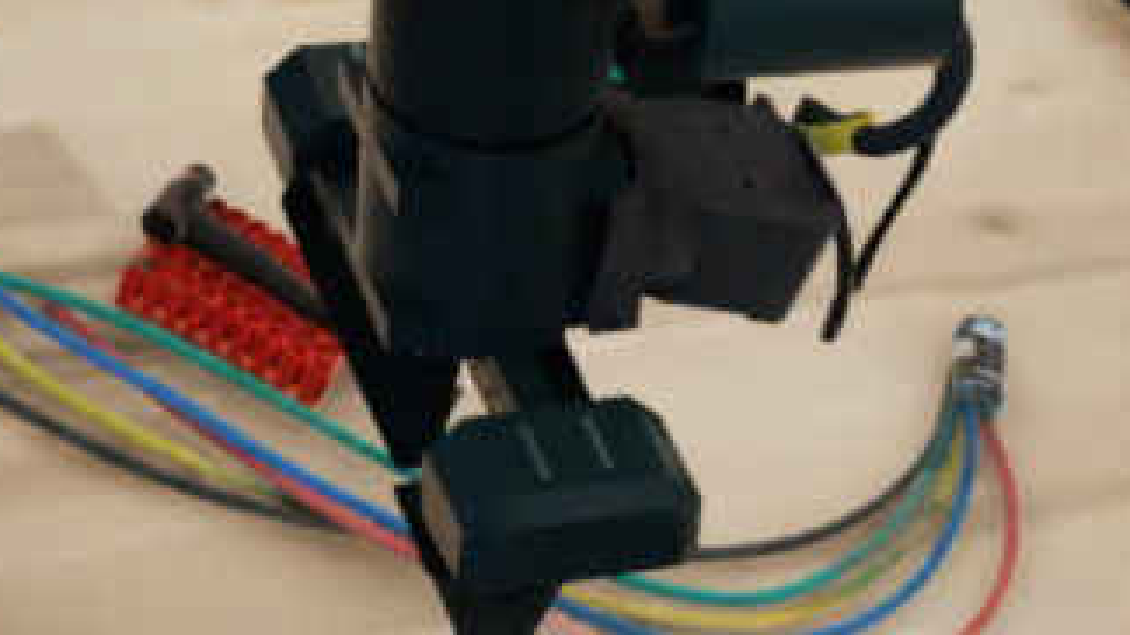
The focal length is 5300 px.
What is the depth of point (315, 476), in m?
1.514
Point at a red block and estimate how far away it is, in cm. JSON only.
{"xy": [252, 333], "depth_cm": 155.9}
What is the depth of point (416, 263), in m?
1.248
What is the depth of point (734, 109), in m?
1.303
